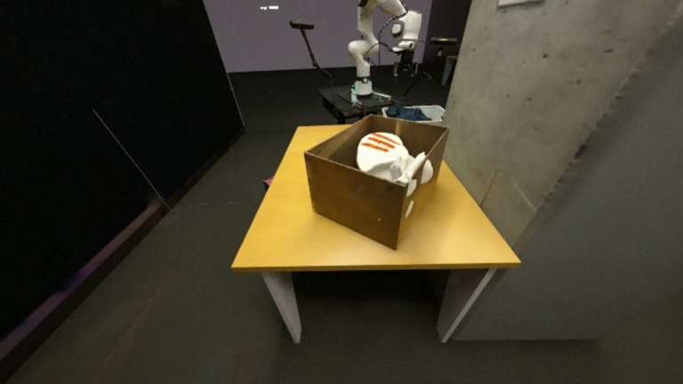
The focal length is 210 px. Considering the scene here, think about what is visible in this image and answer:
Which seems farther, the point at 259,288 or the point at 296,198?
the point at 259,288

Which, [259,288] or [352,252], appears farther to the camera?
[259,288]

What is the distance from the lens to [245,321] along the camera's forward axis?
4.117 feet

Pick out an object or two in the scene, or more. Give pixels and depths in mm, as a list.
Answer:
- white cloth [414, 166]: 604 mm
- brown cardboard box [329, 197]: 764 mm

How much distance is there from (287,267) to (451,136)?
3.203 ft

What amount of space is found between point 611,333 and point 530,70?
151.2cm

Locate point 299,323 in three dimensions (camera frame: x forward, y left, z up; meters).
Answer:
(1.162, 0.231, -0.717)

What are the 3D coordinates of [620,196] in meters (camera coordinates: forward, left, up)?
(0.542, -0.712, -0.010)

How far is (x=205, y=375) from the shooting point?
1.062m

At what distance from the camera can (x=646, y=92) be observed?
396 mm

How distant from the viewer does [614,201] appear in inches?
21.77

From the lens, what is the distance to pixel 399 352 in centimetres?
110.4

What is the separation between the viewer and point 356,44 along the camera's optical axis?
165.1cm

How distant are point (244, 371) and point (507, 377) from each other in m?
1.279

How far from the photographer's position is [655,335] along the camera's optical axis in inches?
43.90

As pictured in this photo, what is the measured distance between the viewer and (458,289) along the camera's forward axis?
0.929m

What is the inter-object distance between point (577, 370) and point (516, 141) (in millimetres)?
1221

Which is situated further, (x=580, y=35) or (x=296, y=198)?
(x=296, y=198)
